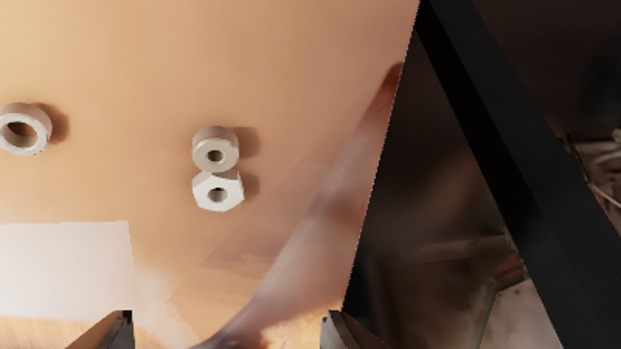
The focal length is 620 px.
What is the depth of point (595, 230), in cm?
51.6
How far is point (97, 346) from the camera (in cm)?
11.9
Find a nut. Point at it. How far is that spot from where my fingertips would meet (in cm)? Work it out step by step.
Where the fingertips would meet: pixel (228, 330), depth: about 14.8 cm
Nut: pixel (202, 199), depth: about 24.1 cm
Forward = object depth - fingertip depth = 24.1 - 14.8 = 9.3 cm
Right of the fingertips: about -1.0 cm
Down from the fingertips: about -2.6 cm
Total distance = sqrt(forward^2 + right^2 + down^2) = sqrt(9.3^2 + (-1.0)^2 + (-2.6)^2) = 9.7 cm
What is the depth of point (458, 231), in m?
1.441
